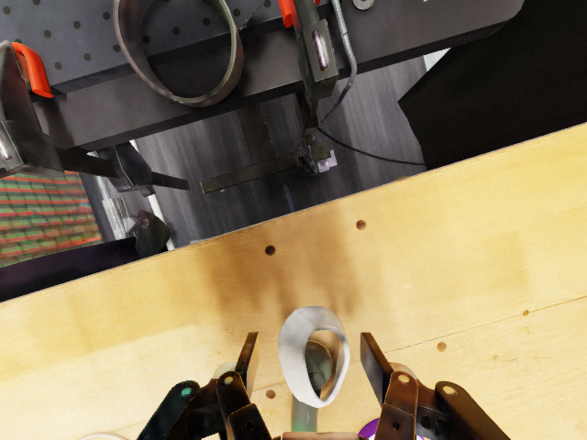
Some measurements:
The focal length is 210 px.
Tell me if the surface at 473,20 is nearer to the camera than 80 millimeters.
no
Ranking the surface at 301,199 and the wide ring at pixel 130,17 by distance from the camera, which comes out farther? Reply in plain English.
The more distant is the surface at 301,199.
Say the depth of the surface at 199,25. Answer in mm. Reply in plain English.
167 millimeters from the camera.
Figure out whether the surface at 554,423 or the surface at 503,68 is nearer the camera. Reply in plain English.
Closer: the surface at 554,423
